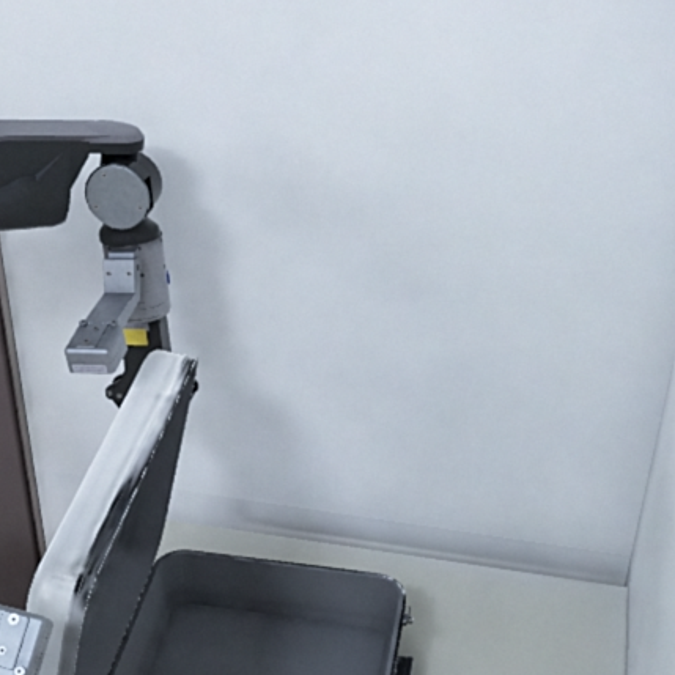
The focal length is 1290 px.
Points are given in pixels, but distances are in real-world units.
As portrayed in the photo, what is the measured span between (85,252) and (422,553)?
0.518 meters

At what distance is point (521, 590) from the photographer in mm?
1425

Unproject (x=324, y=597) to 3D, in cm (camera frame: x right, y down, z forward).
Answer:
(-1.4, 27.8, 136.4)

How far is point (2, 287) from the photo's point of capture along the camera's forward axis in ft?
4.668

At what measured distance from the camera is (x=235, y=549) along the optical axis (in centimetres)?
147.2

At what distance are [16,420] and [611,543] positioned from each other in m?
0.886

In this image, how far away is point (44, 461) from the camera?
5.086 ft

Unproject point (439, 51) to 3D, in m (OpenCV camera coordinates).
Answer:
(0.092, -0.256, 1.196)

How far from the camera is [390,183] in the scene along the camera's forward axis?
127.2 cm

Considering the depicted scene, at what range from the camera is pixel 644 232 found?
4.087 feet

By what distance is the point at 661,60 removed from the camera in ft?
3.808

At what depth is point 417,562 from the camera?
146.2cm
